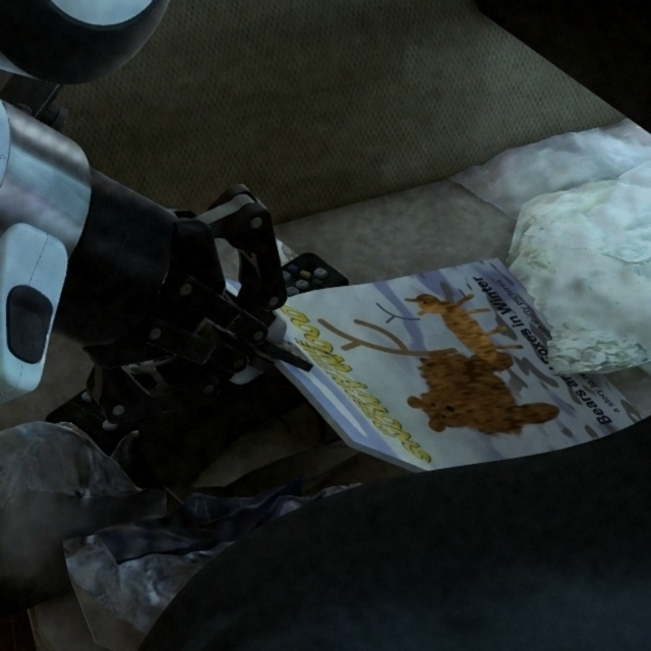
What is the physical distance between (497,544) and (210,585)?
11.2cm

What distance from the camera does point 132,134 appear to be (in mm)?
1138

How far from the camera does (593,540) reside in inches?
30.12

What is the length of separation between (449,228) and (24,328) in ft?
1.481

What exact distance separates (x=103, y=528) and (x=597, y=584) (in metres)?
0.294

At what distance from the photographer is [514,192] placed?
123.5 centimetres

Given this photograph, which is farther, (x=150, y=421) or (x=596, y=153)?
(x=596, y=153)

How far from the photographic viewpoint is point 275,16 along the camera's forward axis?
1.165 m

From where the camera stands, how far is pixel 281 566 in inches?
29.33

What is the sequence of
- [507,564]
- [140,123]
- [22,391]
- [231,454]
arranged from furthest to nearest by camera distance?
[140,123]
[231,454]
[22,391]
[507,564]

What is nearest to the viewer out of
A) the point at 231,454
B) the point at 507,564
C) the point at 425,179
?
the point at 507,564

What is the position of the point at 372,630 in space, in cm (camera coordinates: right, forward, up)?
(1.7, 71.7, -11.1)

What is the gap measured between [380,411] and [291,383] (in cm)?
5.6

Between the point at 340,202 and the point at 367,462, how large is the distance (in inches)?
9.24

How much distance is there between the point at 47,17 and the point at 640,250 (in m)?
0.533

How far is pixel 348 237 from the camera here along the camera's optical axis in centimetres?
120.3

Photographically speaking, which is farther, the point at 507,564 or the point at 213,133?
the point at 213,133

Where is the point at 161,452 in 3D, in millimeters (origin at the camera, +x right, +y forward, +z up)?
(-82, 977, -63)

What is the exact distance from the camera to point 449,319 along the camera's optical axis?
3.601 ft

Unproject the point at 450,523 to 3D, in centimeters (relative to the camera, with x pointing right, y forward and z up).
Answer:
(4.8, 75.9, -7.6)

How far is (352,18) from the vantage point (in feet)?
3.876

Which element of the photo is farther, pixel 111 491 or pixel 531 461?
pixel 111 491

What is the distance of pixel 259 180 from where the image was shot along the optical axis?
1.188 metres
